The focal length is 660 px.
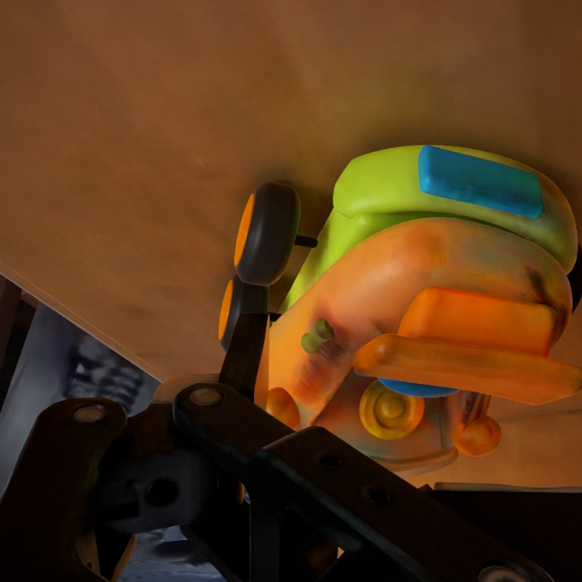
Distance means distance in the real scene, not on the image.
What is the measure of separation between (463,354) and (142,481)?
71 mm

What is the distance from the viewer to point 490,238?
5.91 inches

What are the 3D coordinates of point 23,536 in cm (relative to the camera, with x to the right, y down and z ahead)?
(-3.2, 3.0, 7.9)

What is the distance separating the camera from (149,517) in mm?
108

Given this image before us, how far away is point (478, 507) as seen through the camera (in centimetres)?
9.0

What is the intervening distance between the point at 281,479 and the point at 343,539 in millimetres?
12

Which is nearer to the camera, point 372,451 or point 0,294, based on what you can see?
point 372,451

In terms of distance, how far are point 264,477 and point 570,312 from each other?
0.102 metres

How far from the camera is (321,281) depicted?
6.64 inches

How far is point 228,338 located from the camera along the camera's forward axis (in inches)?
8.25

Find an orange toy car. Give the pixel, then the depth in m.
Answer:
(368, 318), 0.154 m

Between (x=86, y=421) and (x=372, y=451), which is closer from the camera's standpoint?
(x=86, y=421)

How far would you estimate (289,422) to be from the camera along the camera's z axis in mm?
181

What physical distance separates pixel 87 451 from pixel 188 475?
0.019 m

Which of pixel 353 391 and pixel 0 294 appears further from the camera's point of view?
pixel 0 294

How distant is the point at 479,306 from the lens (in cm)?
14.6

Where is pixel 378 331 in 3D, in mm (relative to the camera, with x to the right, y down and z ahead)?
(21, 10, 156)

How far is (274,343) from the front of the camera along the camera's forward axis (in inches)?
7.49
